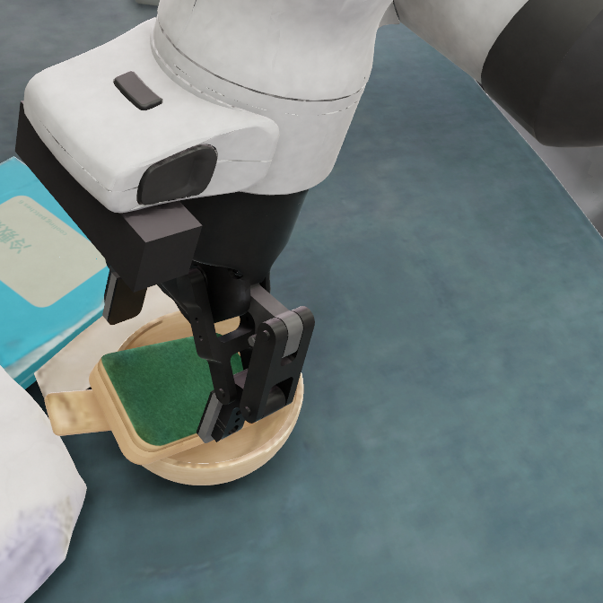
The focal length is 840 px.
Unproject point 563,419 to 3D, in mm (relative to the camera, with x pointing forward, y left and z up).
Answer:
(565, -177, -79)

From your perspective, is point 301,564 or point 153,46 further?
point 301,564

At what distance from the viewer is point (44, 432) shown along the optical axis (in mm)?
473

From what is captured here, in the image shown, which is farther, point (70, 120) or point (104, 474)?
point (104, 474)

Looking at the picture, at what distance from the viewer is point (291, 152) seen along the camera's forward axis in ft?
1.055

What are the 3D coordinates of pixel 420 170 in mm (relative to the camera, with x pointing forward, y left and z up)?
(726, -105, 116)

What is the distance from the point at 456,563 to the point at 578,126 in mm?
286

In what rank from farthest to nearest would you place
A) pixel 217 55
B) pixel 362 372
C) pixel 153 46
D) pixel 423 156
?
pixel 423 156
pixel 362 372
pixel 153 46
pixel 217 55

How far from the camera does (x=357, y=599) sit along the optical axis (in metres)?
0.471

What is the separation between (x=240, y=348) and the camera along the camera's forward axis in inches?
16.11

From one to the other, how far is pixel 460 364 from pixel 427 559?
0.147 m

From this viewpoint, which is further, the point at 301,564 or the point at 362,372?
the point at 362,372

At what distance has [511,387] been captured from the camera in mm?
579

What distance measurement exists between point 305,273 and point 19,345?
209mm

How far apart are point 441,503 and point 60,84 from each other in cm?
33.9

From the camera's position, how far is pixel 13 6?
0.825 meters

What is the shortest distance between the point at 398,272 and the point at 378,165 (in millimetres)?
128

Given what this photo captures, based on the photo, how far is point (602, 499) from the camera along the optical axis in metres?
0.528

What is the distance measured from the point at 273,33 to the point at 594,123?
0.398 ft

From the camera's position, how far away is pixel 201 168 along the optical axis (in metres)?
0.305

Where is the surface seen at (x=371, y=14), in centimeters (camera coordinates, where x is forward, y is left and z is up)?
(29.5, -2.5, 10.4)

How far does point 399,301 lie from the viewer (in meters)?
0.620

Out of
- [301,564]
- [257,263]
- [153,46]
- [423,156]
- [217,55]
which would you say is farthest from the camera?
[423,156]
